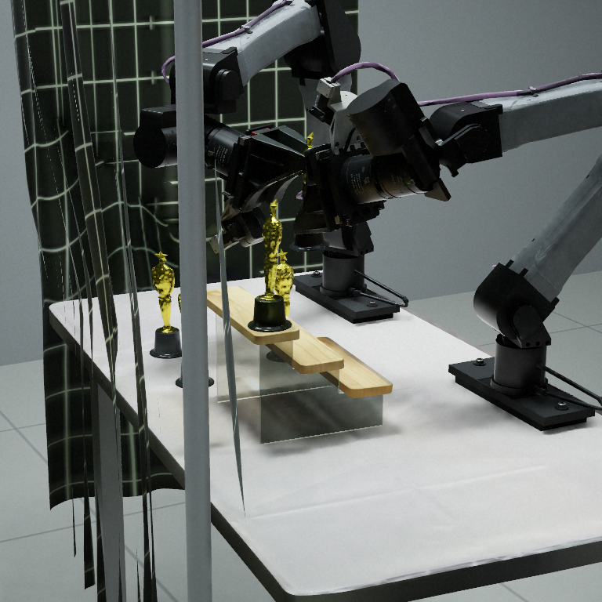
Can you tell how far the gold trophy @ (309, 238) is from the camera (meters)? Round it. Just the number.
1.8
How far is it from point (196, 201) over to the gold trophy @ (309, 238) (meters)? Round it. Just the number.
0.7
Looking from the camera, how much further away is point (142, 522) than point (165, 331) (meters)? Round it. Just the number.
1.2
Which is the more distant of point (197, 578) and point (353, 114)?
point (353, 114)
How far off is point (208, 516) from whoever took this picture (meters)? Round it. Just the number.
1.2
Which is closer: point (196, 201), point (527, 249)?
point (196, 201)
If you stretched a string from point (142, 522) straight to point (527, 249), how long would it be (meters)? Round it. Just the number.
1.6
